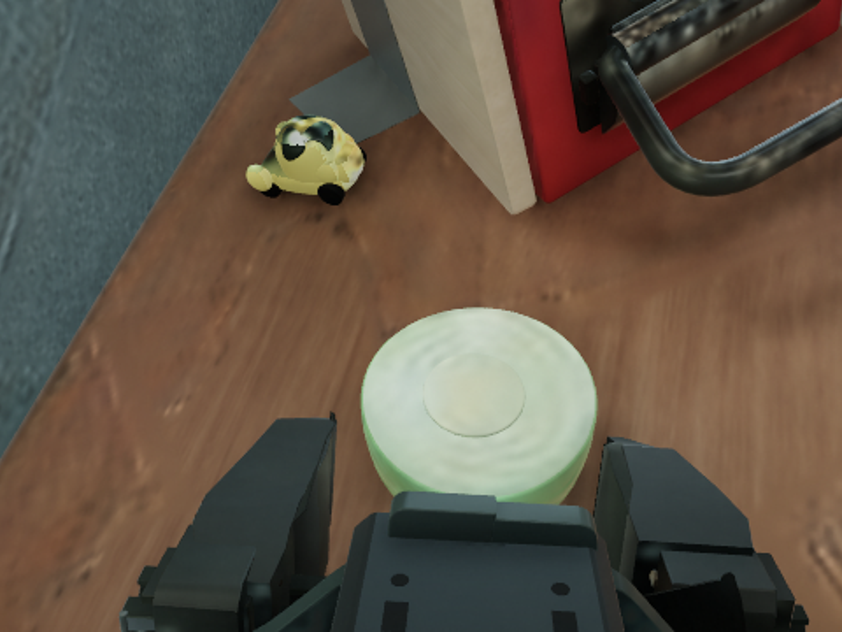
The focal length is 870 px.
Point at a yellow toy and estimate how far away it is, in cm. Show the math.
Location: (332, 164)
Opposite edges: (275, 142), (345, 190)
Span in the image = sqrt((345 - 275)^2 + (190 - 142)^2) = 85 px
Real span: about 2.7 cm
Distance = focal length * real span / span in the image = 870 * 2.7 / 85 = 27.6 cm
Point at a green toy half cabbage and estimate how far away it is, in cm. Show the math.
Location: (428, 422)
Opposite edges: (361, 397), (596, 410)
Span in the image = sqrt((596 - 361)^2 + (410 - 397)^2) = 235 px
Real span: about 5.0 cm
Distance = focal length * real span / span in the image = 870 * 5.0 / 235 = 18.5 cm
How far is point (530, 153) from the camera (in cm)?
25.1
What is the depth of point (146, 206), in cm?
32.8
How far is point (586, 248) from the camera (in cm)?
25.0
